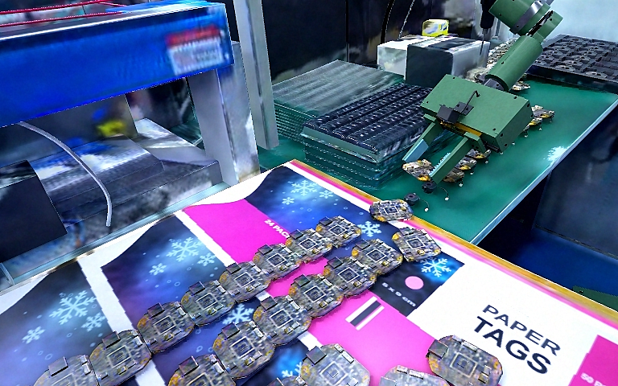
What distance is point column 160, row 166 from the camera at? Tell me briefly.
Estimated at 0.68 m.

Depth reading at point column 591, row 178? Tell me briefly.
Depth: 1.52 m.

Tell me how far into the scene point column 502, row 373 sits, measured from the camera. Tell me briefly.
Looks like 0.33 m.

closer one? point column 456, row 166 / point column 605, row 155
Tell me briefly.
Point column 456, row 166.

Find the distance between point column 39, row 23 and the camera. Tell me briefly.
0.73 m, roughly.

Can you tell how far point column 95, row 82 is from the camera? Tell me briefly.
Close to 0.47 m.

